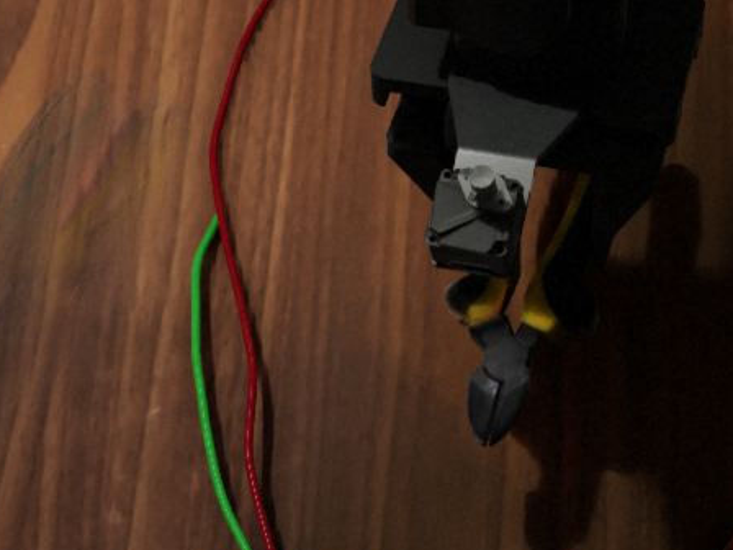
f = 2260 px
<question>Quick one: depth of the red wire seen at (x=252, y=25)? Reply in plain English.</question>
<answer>The depth is 36.7 inches.</answer>
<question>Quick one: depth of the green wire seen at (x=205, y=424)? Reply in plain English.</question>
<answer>The depth is 33.1 inches.</answer>
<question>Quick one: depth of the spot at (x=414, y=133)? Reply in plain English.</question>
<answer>The depth is 30.0 inches.</answer>
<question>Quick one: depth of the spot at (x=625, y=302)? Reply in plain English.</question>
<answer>The depth is 33.9 inches.</answer>
